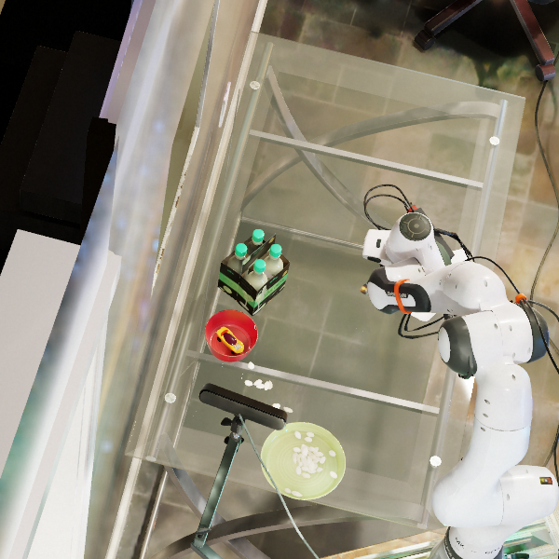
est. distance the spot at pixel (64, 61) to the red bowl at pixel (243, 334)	0.7 m.
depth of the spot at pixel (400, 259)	4.2 m.
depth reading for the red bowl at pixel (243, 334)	4.4 m.
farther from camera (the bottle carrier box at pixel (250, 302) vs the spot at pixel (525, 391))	The bottle carrier box at pixel (250, 302).
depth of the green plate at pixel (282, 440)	4.3 m.
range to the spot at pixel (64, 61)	4.1 m.
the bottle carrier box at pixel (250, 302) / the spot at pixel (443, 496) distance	0.8 m.
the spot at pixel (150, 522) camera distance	4.9 m.
